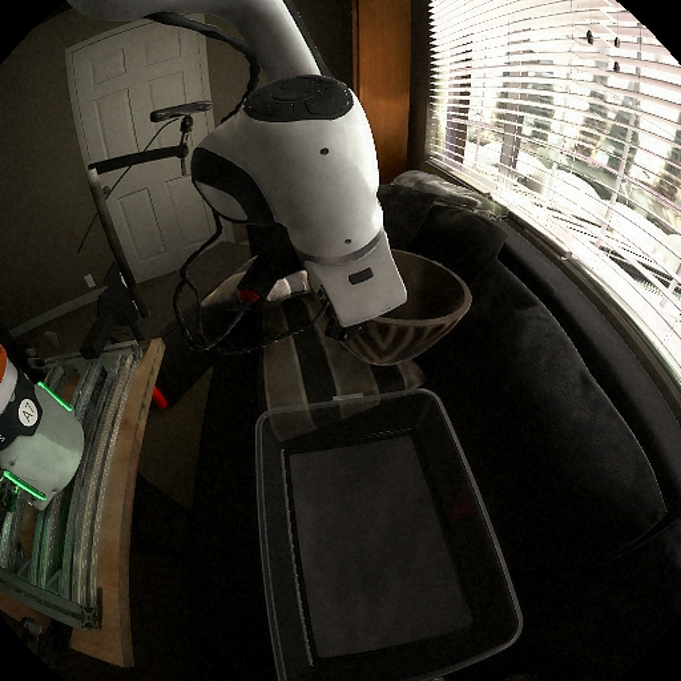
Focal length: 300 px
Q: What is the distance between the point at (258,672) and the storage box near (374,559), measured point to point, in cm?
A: about 35.0 cm
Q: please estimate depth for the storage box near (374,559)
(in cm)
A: about 49.3 cm
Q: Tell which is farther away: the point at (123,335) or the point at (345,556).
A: the point at (123,335)
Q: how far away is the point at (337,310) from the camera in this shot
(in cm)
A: about 25.0 cm
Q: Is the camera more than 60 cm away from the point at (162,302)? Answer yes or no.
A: yes
